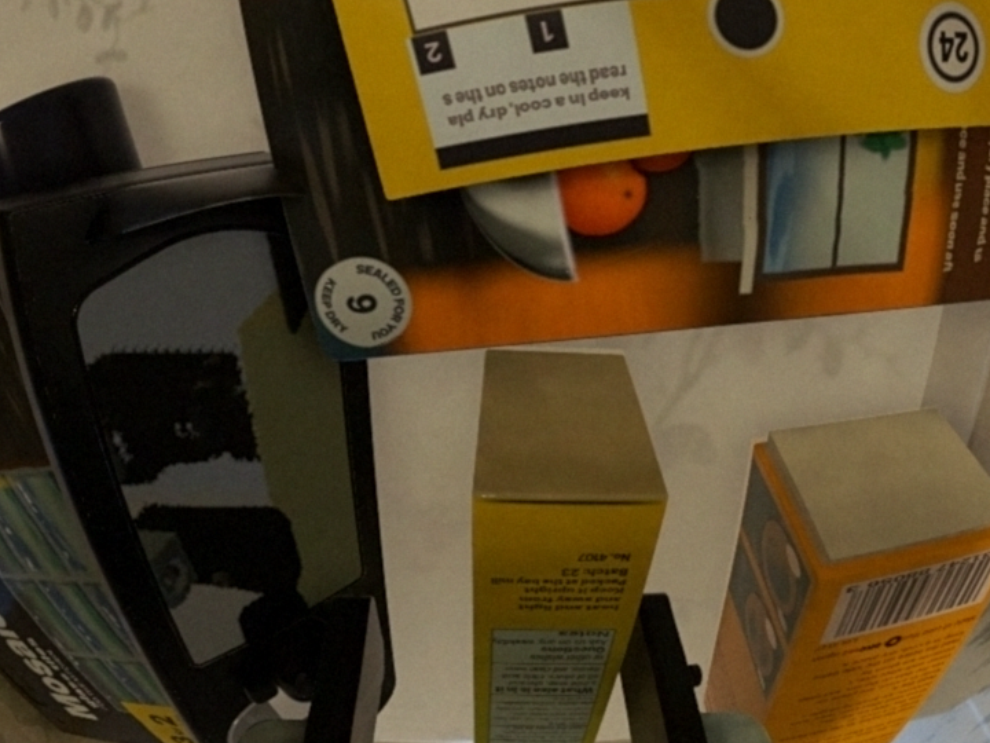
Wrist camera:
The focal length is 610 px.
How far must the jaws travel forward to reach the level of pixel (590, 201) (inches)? about 0.2 inches
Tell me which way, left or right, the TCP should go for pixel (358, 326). left
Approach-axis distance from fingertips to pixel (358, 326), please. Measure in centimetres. about 0.8 centimetres
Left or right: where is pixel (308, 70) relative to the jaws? left
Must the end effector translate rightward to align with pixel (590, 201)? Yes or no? yes
